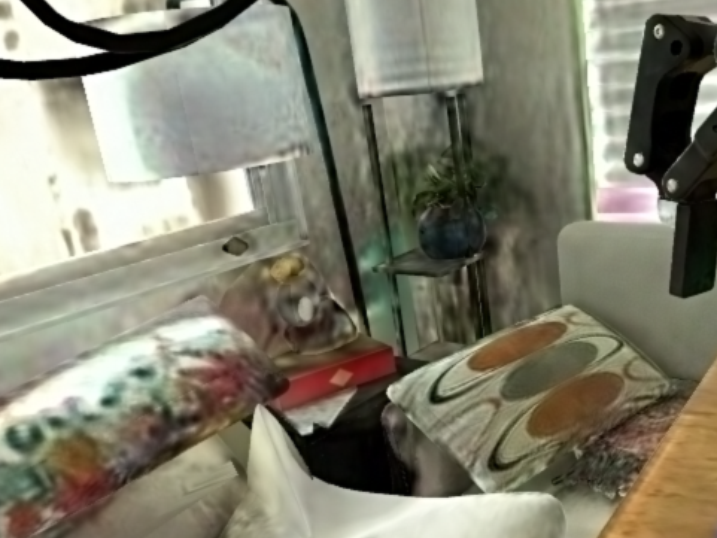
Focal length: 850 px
1. Depth to the arc lamp at <197, 96>, please. Reply in plain English.
It's 1.42m away.
2. Give me the direct distance from the potted plant at <437, 237> to the patterned cushion at <515, 383>. Reply in plain English.
approx 0.71m
3. Tell me if the point at <243, 96> is nearer to the camera than 3m.
Yes
4. Estimate depth: the point at <301, 397>. Reply in plain English.
Maybe 1.65m.
